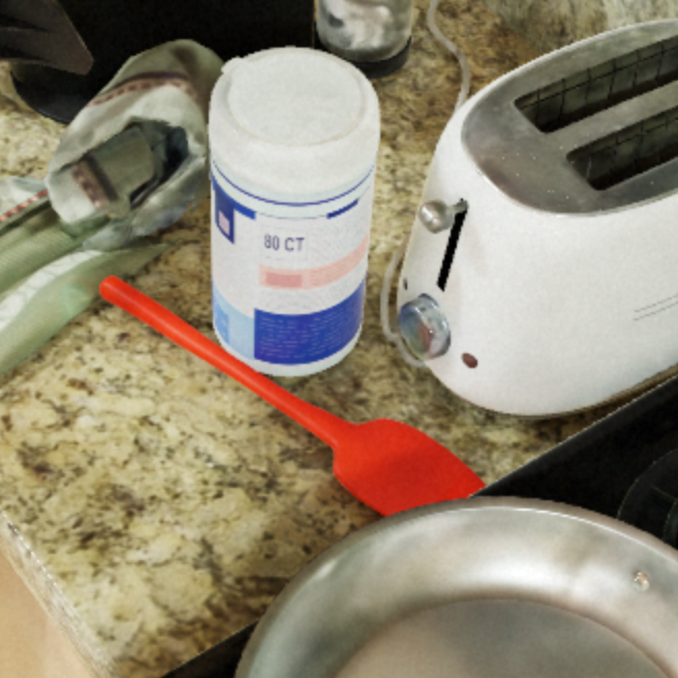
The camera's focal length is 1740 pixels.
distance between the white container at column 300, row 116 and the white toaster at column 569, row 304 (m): 0.205
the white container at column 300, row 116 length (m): 0.229
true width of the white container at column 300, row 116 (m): 0.104
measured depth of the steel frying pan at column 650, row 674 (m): 1.007
